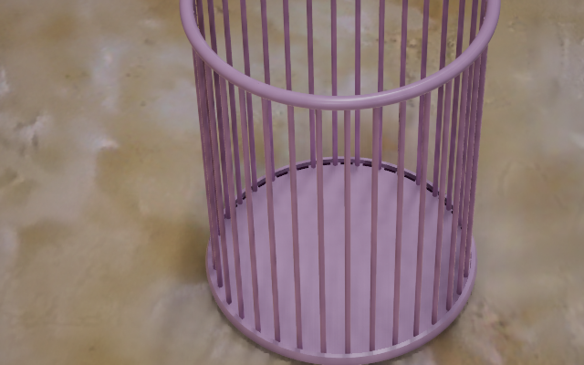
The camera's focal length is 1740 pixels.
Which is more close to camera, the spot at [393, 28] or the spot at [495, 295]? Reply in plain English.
For the spot at [393, 28] versus the spot at [495, 295], closer to the camera is the spot at [495, 295].
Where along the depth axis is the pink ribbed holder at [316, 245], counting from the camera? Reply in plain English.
The camera sees the pink ribbed holder at [316, 245] at a depth of 49.9 centimetres.
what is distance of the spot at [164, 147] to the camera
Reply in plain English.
The distance from the camera to the spot at [164, 147] is 53.2 centimetres.
